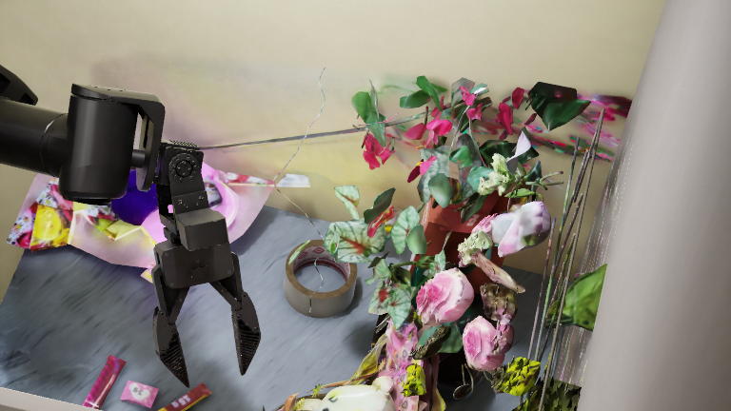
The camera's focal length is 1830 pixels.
At what distance from the camera does the magenta snack packet at pixel (x=109, y=375) appear in meters? Just the number.
Answer: 2.26
What's the distance from my viewpoint to the pink paper at pixel (x=234, y=202) in meters? Just the number.
Answer: 2.38
Estimate depth: the pink candy at pixel (x=145, y=399). Measure in meters. Just the number.
Answer: 2.25
is point (x=565, y=106) further away than 1.1 m from cam
(Y/N)
Answer: Y.
How far away does point (x=483, y=163) sit from the point where this was shot in meters? Just the number.
Answer: 2.18
Point (x=44, y=160) is how far from the camera in meters? Just the number.
Answer: 2.05
How much is the distance from the pink candy at pixel (x=145, y=399) to the magenta snack packet at pixel (x=109, y=375) in meters? Just the number.
Answer: 0.05
